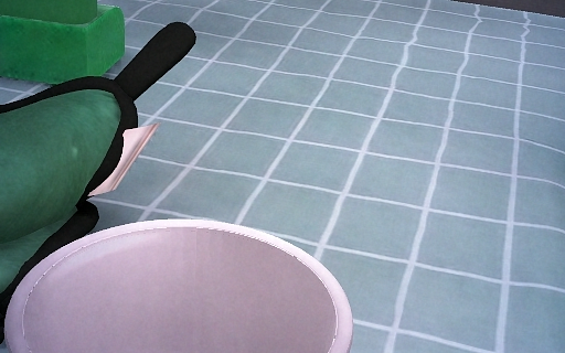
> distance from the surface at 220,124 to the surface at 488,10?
13.0 inches.
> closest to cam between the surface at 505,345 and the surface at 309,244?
The surface at 505,345.
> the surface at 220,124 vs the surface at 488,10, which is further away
The surface at 488,10.
